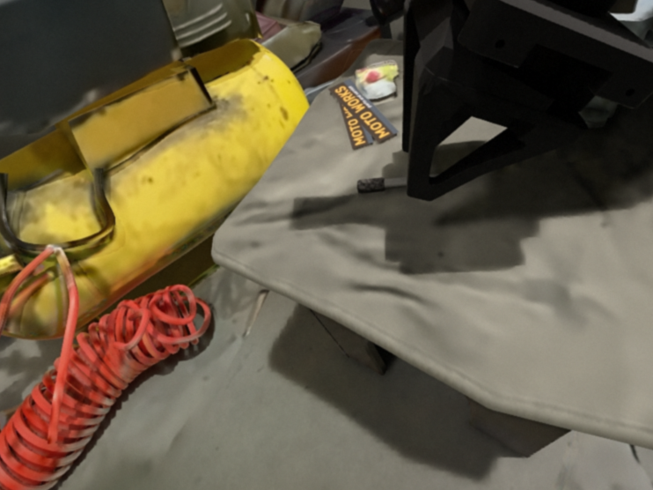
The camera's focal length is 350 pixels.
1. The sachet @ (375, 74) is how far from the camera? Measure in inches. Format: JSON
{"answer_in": 12.5}
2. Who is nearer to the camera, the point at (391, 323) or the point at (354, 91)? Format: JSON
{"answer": "point at (391, 323)"}
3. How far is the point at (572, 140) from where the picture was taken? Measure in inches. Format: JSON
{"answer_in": 4.6}
